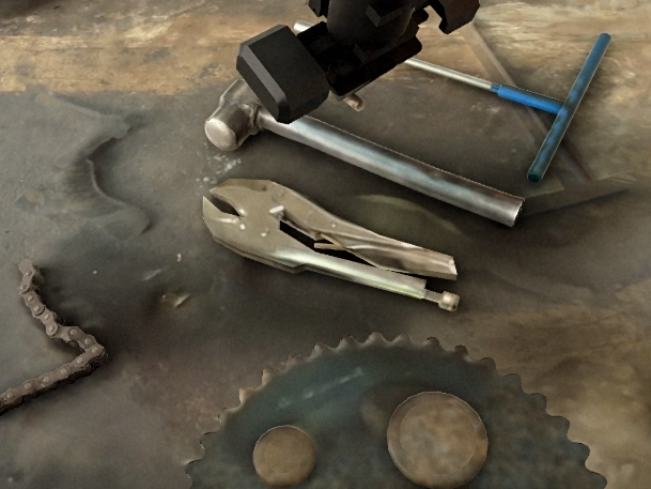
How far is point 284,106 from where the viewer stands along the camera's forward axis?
0.47m

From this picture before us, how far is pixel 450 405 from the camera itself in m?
0.30

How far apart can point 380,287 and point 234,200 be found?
0.15 metres

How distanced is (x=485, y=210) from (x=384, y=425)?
318 mm

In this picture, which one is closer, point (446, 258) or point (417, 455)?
point (417, 455)

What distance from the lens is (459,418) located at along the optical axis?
295 mm

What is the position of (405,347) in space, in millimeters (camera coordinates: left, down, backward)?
(-36, 47, -319)

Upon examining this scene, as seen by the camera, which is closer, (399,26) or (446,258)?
(399,26)

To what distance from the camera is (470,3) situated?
1.709 ft

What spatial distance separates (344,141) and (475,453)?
375 millimetres

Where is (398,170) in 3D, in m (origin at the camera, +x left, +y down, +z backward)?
(-0.062, -0.063, -0.599)

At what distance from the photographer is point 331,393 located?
12.09 inches

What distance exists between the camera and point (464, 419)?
11.58 inches

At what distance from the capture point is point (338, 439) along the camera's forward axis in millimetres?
295

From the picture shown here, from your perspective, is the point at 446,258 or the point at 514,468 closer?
the point at 514,468

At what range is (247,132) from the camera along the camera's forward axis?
64.3 centimetres
